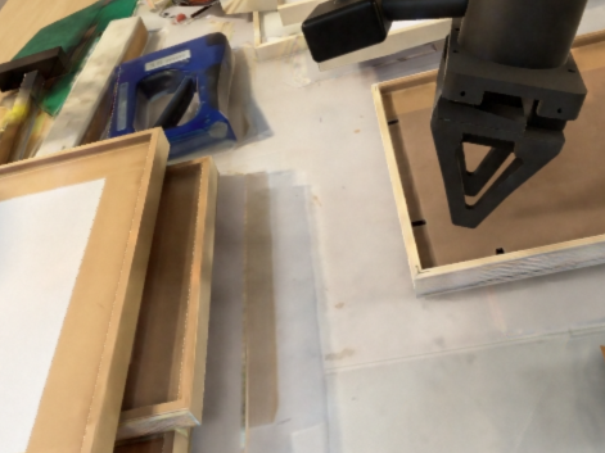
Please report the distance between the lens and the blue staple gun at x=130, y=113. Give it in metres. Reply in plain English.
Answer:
The blue staple gun at x=130, y=113 sits about 0.574m away.
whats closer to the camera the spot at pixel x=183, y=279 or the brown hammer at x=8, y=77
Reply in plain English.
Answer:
Pretty sure it's the spot at pixel x=183, y=279.
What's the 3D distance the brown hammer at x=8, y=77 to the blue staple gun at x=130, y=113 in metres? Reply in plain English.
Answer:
Around 0.249m, point to point.
